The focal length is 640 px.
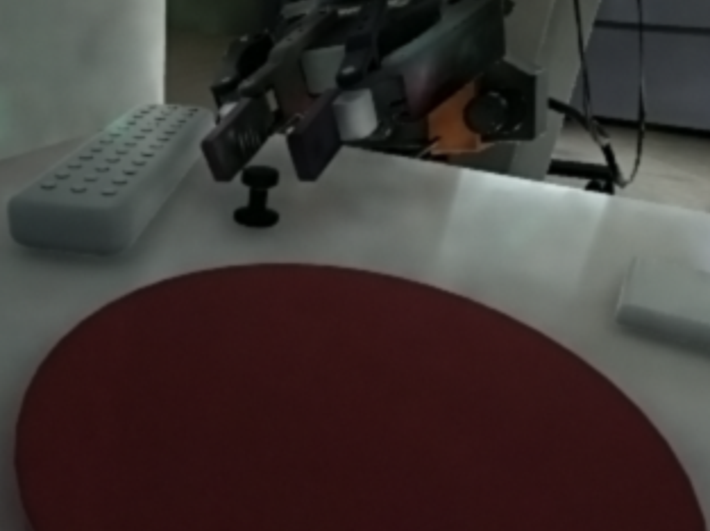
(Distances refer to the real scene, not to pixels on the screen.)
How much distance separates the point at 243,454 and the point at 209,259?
0.399ft

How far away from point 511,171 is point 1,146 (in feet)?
2.055

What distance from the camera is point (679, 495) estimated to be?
149 millimetres

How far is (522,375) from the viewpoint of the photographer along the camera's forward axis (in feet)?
0.596

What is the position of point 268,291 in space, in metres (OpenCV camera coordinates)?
(-0.029, 0.009, 0.202)

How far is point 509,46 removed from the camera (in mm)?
776

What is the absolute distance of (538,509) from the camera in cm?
13.6

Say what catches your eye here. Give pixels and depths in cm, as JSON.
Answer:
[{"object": "table tennis bat", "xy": [434, 482], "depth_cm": 13.7}]

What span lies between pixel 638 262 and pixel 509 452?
144 millimetres

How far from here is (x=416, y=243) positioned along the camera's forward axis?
0.932ft

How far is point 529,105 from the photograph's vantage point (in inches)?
15.71

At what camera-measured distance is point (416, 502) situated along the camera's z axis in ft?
0.427

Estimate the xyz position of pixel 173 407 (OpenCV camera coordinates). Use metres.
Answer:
(-0.042, 0.034, 0.141)

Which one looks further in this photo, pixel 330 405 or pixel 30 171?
pixel 30 171

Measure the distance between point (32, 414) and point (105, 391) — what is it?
18mm

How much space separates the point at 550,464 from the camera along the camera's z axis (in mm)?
150
